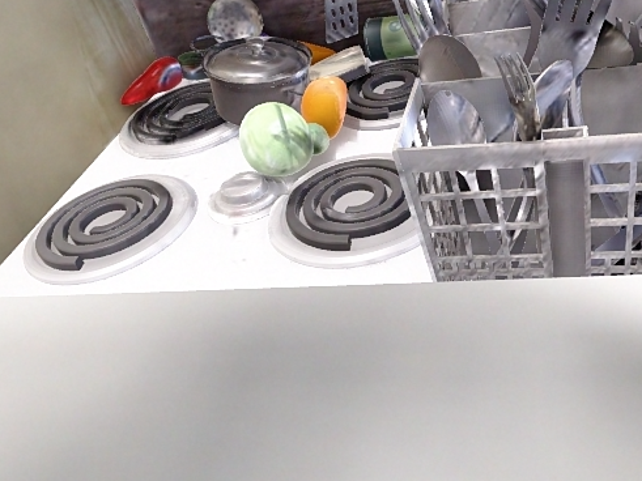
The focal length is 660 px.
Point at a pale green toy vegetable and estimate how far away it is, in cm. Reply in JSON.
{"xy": [277, 137], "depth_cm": 46.8}
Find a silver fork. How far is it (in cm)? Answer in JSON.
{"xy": [530, 119], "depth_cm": 25.0}
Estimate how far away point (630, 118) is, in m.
0.311
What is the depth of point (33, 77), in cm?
51.9
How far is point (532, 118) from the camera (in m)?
0.249
